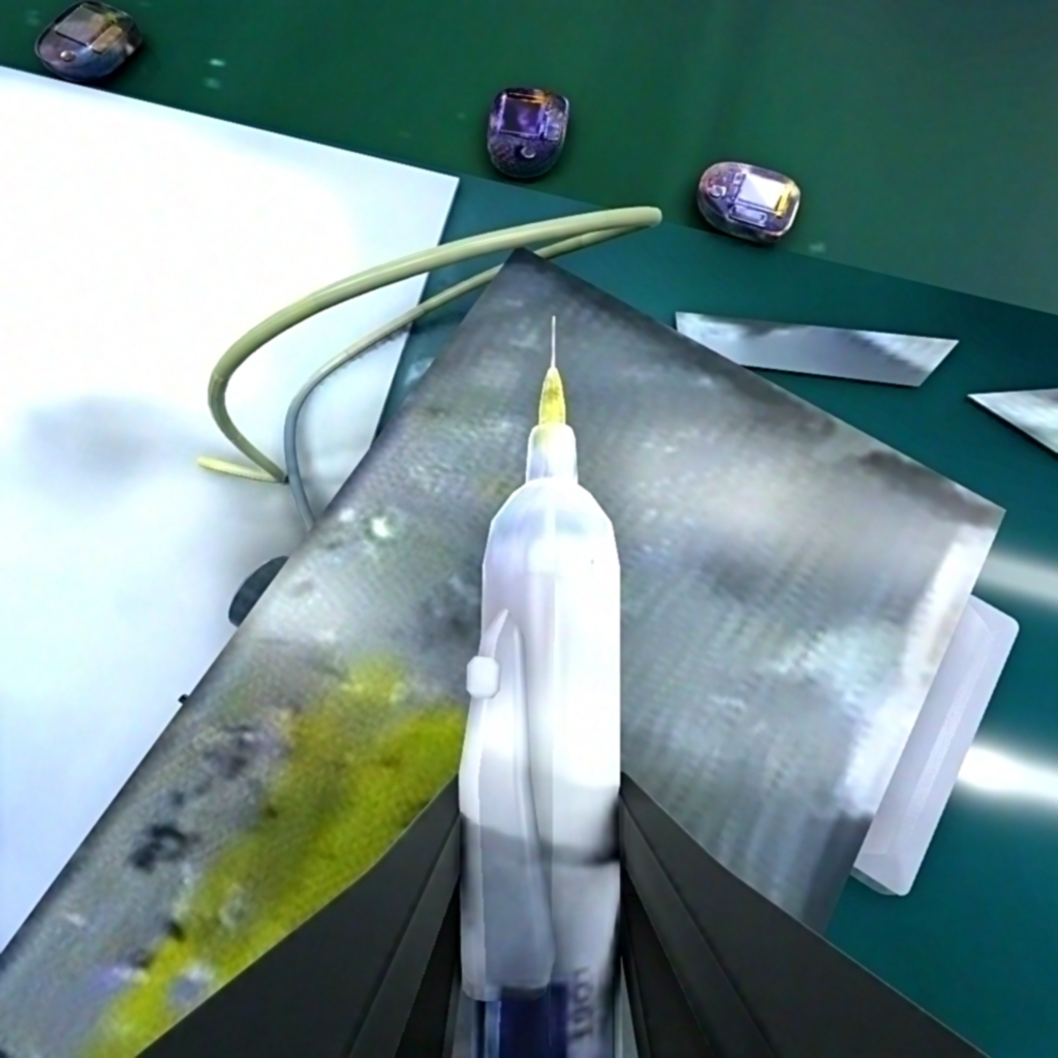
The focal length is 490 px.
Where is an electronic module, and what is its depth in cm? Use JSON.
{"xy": [769, 211], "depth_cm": 20.9}
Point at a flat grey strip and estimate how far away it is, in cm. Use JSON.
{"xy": [872, 366], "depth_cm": 20.1}
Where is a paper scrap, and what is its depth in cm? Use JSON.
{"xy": [1041, 405], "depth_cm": 19.9}
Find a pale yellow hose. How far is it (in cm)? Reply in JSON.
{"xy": [628, 222], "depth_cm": 12.3}
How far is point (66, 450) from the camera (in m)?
0.191
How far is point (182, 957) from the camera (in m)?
0.107
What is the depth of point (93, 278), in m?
0.206
